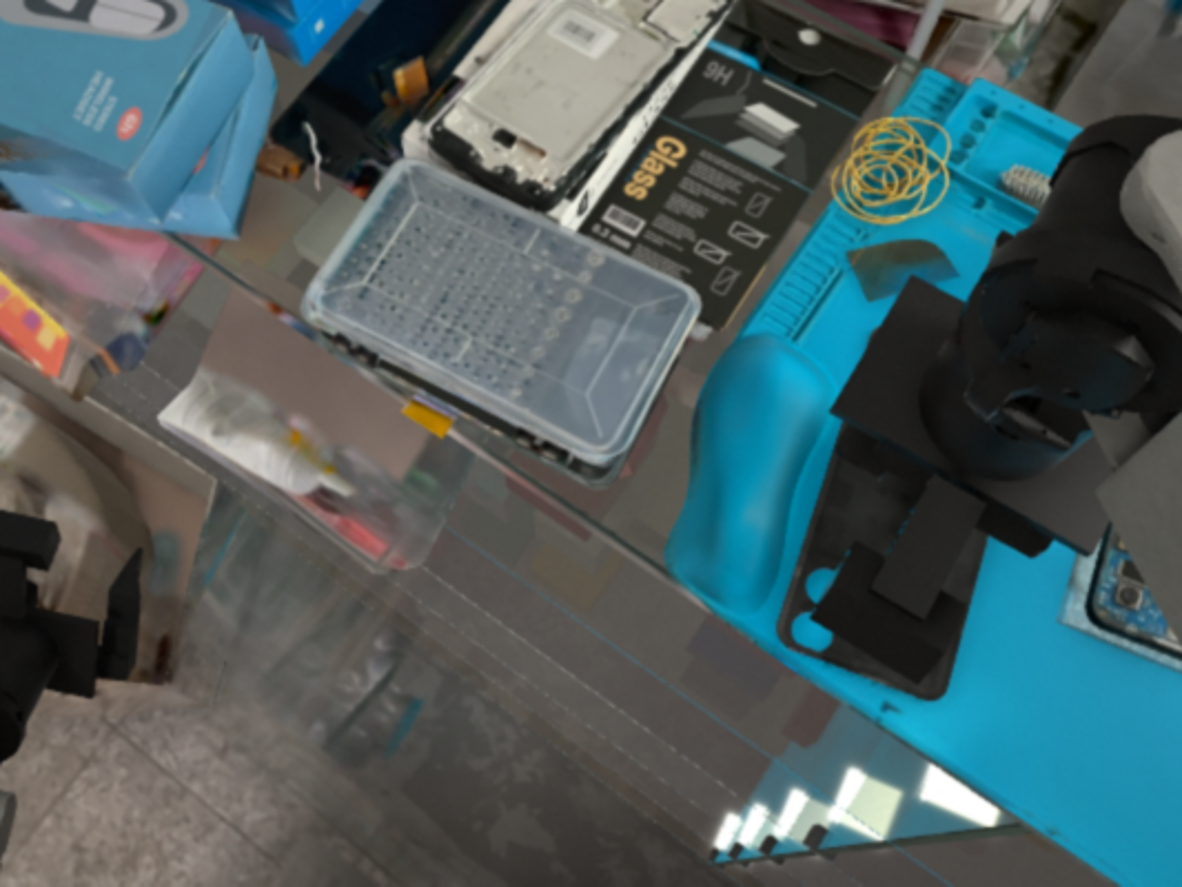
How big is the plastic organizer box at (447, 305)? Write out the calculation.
Actual size: about 16.6 cm
Endpoints: (332, 250), (656, 404)
Apparent size = sqrt((656 - 332)^2 + (404 - 250)^2) = 359 px
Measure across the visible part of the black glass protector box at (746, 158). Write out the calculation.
Actual size: about 9.2 cm
Endpoints: (663, 104), (809, 199)
Apparent size = sqrt((809 - 663)^2 + (199 - 104)^2) = 174 px
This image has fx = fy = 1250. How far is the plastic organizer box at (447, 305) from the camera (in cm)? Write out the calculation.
Distance from the camera = focal length * actual size / apparent size = 1250 * 16.6 / 359 = 57.8 cm
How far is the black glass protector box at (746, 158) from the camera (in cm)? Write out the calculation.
Distance from the camera = focal length * actual size / apparent size = 1250 * 9.2 / 174 = 66.1 cm
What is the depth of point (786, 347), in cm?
60.5
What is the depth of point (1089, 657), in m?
0.545
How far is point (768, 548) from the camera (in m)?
0.560
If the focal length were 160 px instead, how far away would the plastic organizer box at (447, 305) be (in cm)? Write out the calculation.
Distance from the camera = focal length * actual size / apparent size = 160 * 16.6 / 359 = 7.4 cm
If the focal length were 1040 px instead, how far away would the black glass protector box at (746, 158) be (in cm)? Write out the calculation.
Distance from the camera = focal length * actual size / apparent size = 1040 * 9.2 / 174 = 55.0 cm
